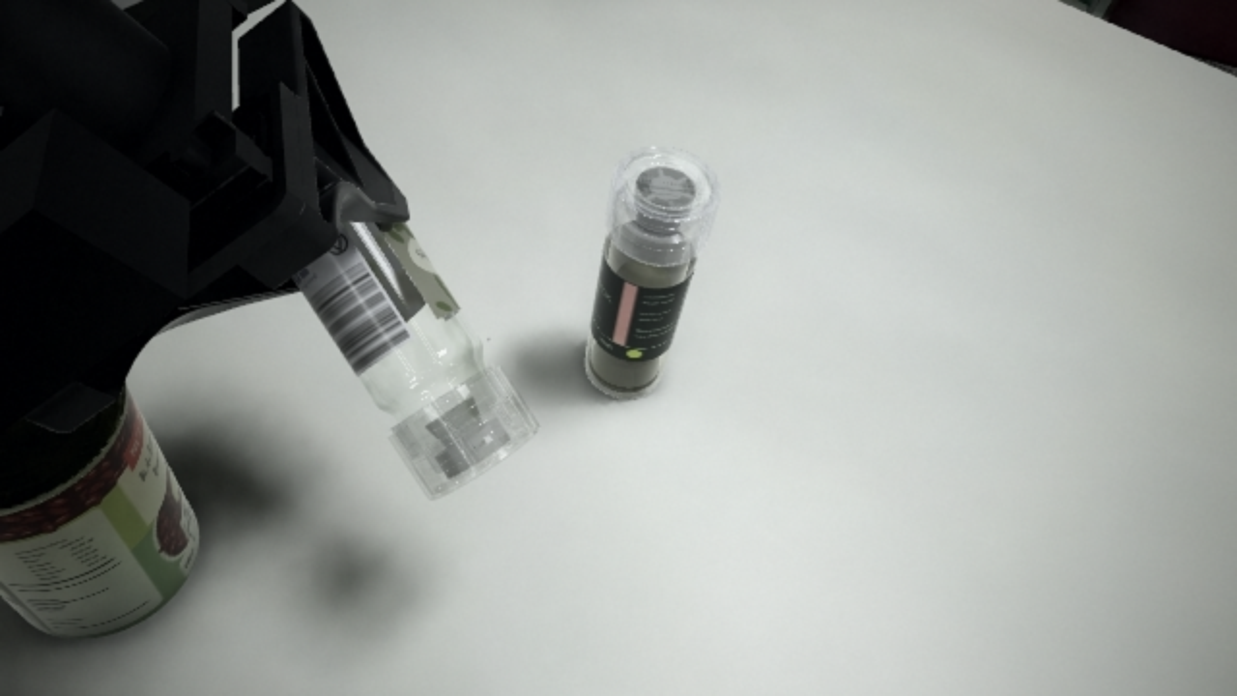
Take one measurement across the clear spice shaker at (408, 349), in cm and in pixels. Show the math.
Real size ≈ 4.2 cm
Edge pixels: (361, 381), (463, 314)
Size in the image = √((463 - 361)² + (381 - 314)²) = 122 px
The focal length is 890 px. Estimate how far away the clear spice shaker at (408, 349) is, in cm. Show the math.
Distance = focal length × real size / size in the image = 890 × 4.2 / 122 = 30.6 cm
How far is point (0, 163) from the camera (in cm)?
13.7
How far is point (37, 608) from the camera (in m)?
0.330
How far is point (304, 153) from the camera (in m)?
0.207
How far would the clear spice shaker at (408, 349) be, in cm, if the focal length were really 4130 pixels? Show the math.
Distance = focal length × real size / size in the image = 4130 × 4.2 / 122 = 142.2 cm
